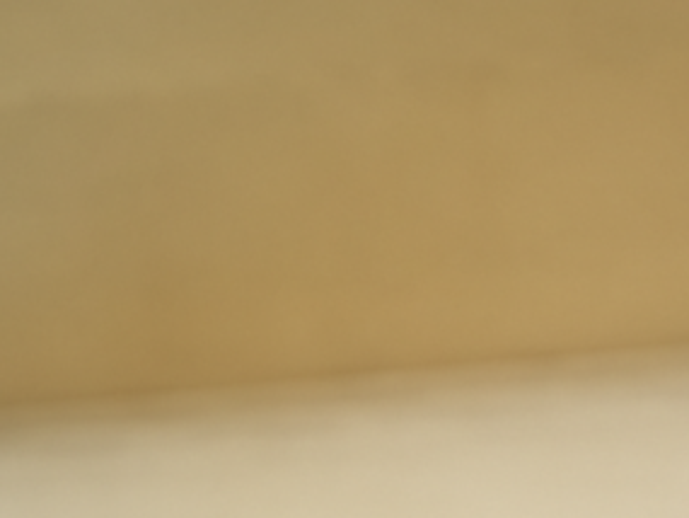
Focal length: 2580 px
Along the viewing direction, how far away is point (375, 228)?
a: 35.1 centimeters
b: 53.6 centimeters
=> b: 53.6 centimeters
In this photo, does point (109, 221) lie less than 20 centimeters from the point the shot was taken from?
a: No
b: Yes
=> a: No
Give the depth of point (571, 56) relative to the camera.
a: 85.8 centimeters
b: 142.8 centimeters
c: 51.5 centimeters
=> c: 51.5 centimeters
how about point (610, 330), is it farther than 41 centimeters from the camera
a: Yes
b: No
=> a: Yes
what is distance of point (240, 168) to the camera
a: 52.3 centimeters
b: 27.6 centimeters
=> a: 52.3 centimeters
What distance separates point (194, 468) from the camera?
a: 27.3 centimeters
b: 55.3 centimeters
=> b: 55.3 centimeters
Compute the norm of the vector from point (109, 221) to point (375, 228).
a: 5.5 centimeters
b: 12.0 centimeters
=> a: 5.5 centimeters
